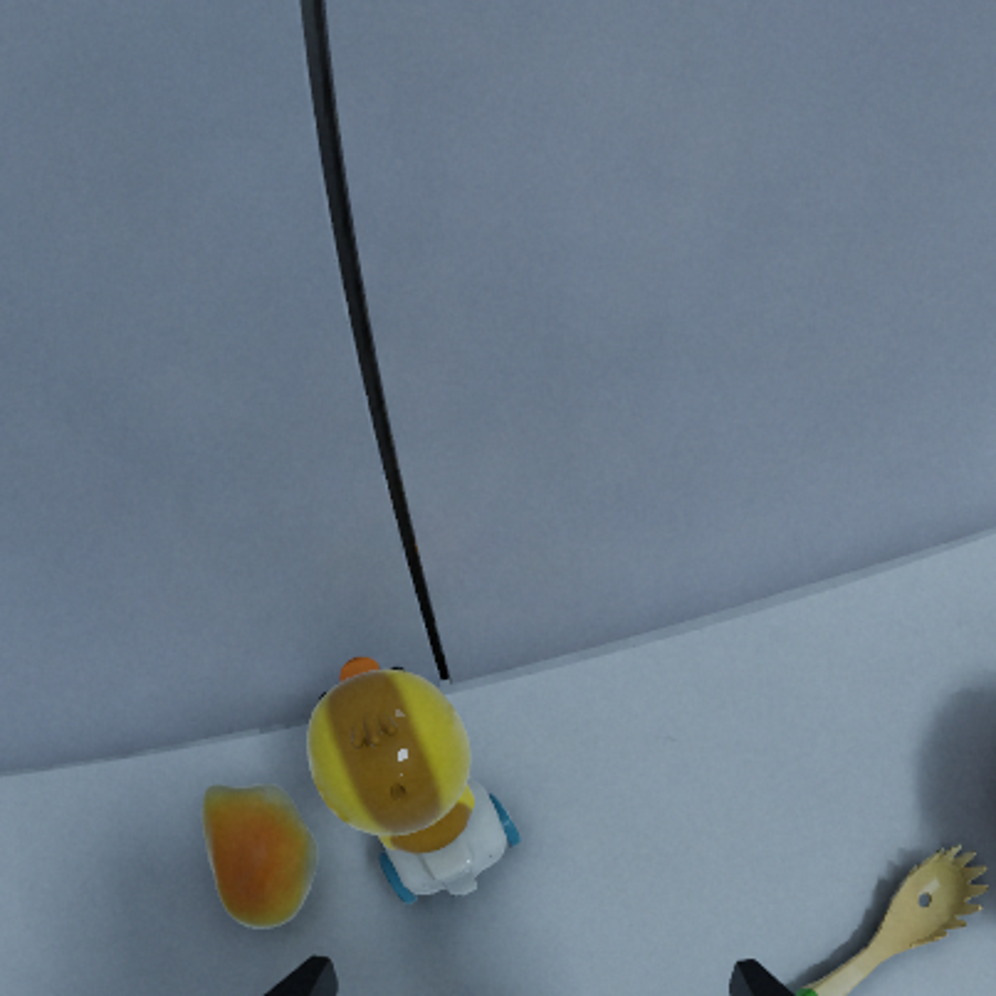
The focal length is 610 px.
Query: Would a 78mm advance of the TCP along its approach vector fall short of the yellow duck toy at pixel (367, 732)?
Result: no
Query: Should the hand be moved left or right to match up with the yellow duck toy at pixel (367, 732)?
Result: left
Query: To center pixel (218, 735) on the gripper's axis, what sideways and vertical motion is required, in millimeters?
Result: left 165mm and down 29mm
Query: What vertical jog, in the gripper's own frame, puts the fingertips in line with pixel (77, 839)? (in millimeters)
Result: down 75mm
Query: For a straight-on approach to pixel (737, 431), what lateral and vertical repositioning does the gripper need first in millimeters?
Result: right 73mm and up 116mm
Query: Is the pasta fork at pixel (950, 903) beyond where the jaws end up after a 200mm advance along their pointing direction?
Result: no
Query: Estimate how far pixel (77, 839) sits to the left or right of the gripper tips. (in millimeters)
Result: left 241mm
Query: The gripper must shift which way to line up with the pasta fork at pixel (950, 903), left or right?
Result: right
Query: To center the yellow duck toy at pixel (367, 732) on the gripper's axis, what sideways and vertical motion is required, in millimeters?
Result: left 45mm and up 35mm
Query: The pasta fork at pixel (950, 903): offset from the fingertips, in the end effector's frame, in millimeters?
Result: right 194mm, down 89mm and forward 90mm
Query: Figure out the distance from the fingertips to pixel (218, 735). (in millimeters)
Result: 234mm
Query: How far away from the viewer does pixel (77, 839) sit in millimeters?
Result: 228mm
